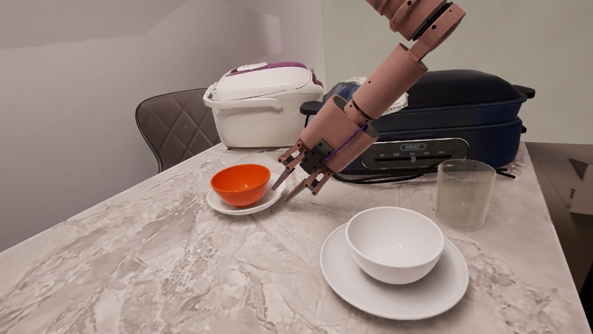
<question>Looking at this photo, is the point at [398, 317] or the clear drinking glass at pixel [471, 204] farther from where the picture was taken?</question>
<answer>clear drinking glass at pixel [471, 204]</answer>
<question>What's farther from the viewpoint: the white bowl at pixel [398, 238] or the orange bowl at pixel [244, 181]?</question>
<answer>orange bowl</answer>
<question>the depth at the point at [409, 68] in inches? Round it.</question>
<answer>13</answer>
<question>How much distance separates the camera from the point at [420, 224] in inches? Round it.</question>
<answer>15</answer>
<question>What's the depth of the point at [377, 237] in this frame in inches? Round it.</question>
<answer>16</answer>
<question>Distance between the point at [583, 288] and the orange bowl at pixel [244, 181] please
Give it in inches. Round it.</question>
<answer>25</answer>
<question>Which has more distance from the camera: the point at [453, 276] or the point at [583, 288]?</question>
<answer>point at [583, 288]</answer>
